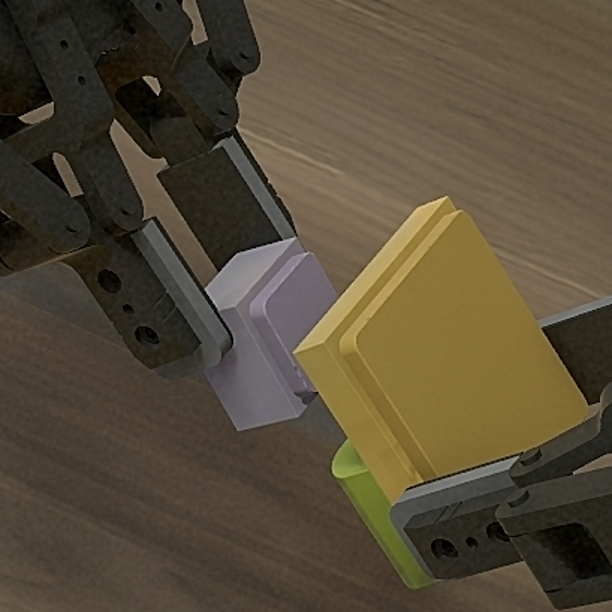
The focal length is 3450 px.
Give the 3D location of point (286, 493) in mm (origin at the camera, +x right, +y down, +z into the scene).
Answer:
(-5, 51, 937)

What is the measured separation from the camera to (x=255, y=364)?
31.89 inches

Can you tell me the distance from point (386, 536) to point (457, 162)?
0.302 metres

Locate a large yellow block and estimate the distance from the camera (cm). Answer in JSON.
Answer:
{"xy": [436, 359], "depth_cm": 77.2}

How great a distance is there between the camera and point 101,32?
0.803 meters

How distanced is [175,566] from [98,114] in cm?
16.8

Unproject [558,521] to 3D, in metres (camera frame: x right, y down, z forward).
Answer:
(0.052, 0.044, 0.703)

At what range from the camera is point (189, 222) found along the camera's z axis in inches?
33.05

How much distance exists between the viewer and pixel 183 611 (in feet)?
2.944

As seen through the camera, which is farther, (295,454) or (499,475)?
(295,454)

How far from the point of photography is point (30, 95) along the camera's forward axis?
0.787 metres

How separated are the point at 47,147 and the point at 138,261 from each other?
3.4 cm

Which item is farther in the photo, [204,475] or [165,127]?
[204,475]

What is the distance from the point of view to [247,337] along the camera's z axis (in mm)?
806

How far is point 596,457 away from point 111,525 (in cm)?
22.5

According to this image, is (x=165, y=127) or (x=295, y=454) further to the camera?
(x=295, y=454)

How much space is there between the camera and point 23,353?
3.166 ft

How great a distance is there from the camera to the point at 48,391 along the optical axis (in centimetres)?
95.5
